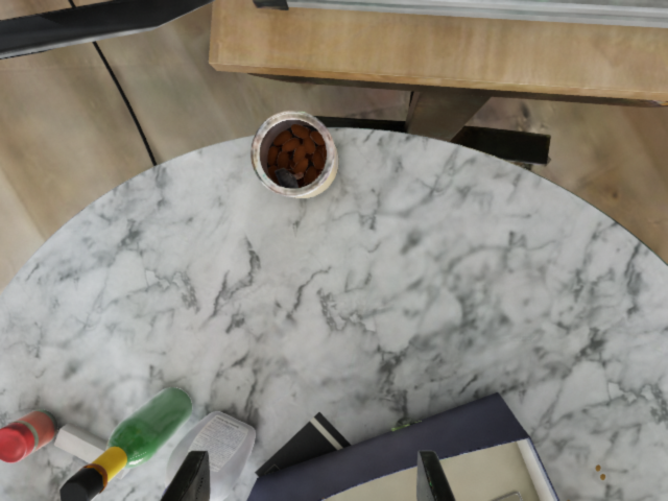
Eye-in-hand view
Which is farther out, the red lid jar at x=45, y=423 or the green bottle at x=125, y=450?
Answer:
red lid jar
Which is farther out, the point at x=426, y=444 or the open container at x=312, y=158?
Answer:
open container at x=312, y=158
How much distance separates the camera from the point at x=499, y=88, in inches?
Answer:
20.4
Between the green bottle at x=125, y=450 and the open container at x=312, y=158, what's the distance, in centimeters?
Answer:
34.8
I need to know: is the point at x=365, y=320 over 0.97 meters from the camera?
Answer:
no
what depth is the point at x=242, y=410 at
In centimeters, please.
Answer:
52.6
